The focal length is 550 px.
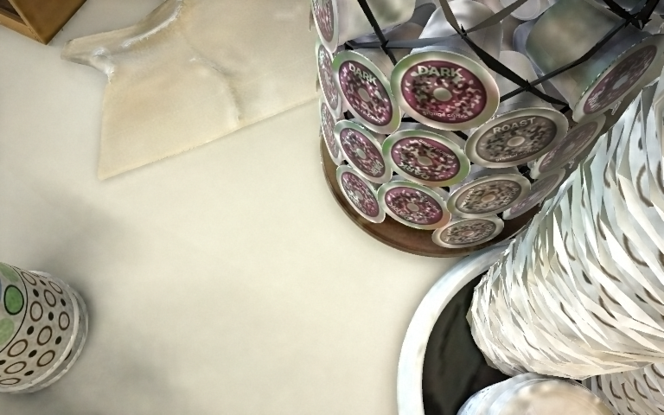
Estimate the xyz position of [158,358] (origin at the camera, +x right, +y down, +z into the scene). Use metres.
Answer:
(-0.131, 0.114, 0.417)

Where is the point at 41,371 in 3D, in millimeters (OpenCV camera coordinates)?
(-206, 116, 390)

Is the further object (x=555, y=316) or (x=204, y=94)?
(x=204, y=94)

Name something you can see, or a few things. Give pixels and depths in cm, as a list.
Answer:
- coffee pod carousel (650, 4): 26.7 cm

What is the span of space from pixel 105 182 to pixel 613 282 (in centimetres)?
41.3

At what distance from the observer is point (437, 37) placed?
9.45 inches

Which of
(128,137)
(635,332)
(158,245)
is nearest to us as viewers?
(635,332)

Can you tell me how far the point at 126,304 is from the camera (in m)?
0.434

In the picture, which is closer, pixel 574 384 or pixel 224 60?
pixel 574 384

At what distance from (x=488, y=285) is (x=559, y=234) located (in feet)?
0.412

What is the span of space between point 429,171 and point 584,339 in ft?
0.412

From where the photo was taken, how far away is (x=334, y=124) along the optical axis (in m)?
0.375

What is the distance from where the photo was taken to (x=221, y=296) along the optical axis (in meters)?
0.434

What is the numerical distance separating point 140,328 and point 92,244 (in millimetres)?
85

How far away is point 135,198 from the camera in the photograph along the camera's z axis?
471 mm

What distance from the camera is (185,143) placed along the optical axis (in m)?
0.486

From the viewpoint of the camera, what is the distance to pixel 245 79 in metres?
0.512

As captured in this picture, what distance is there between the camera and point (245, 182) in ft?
1.554
